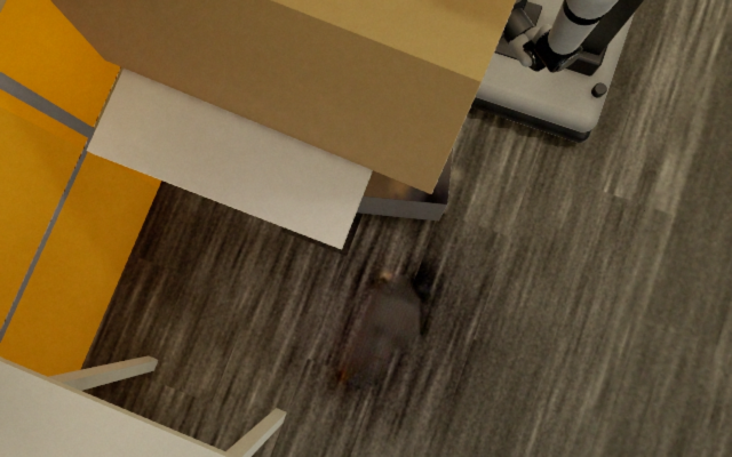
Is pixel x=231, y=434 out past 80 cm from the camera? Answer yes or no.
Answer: yes
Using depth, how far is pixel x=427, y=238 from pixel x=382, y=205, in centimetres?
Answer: 27 cm
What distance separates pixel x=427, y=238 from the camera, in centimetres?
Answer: 188 cm
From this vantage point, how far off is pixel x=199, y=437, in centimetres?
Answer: 183 cm
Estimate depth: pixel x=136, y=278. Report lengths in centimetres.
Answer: 192 cm
